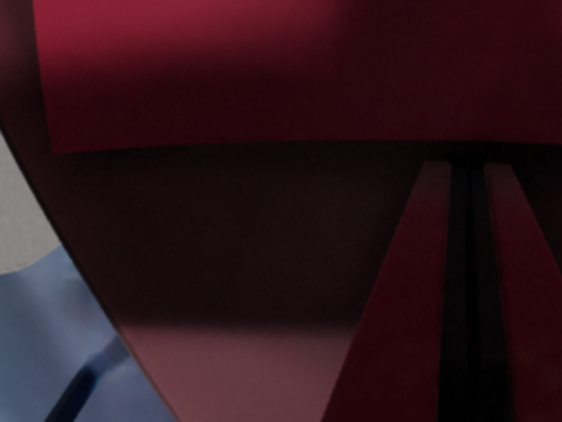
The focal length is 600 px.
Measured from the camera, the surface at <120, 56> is 9 centimeters away.
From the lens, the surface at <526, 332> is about 4 centimeters away.
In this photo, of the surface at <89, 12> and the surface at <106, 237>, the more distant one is the surface at <106, 237>.
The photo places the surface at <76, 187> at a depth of 10 centimeters.
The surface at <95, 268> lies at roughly 11 centimeters from the camera.
